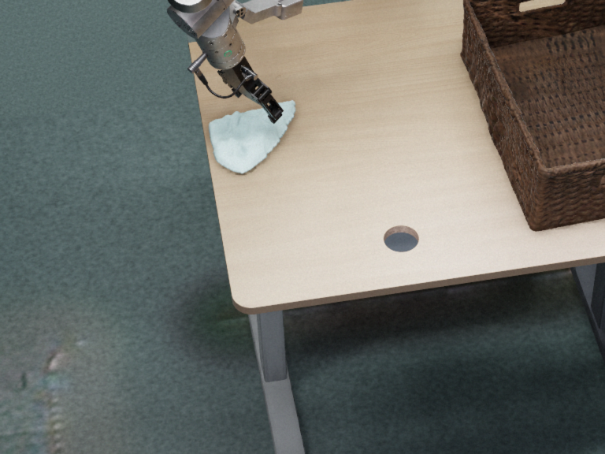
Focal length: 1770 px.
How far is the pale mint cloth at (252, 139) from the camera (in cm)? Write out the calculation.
True size ≈ 11.1 cm
Edges: (212, 147), (285, 133)
Size in pixels = √((285 − 212)² + (147 − 133)²) = 74 px
Distance = focal length × true size / size in pixels = 1770 × 11.1 / 74 = 265.5 cm
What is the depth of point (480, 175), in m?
2.587
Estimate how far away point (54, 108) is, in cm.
357.7
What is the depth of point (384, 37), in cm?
279.1
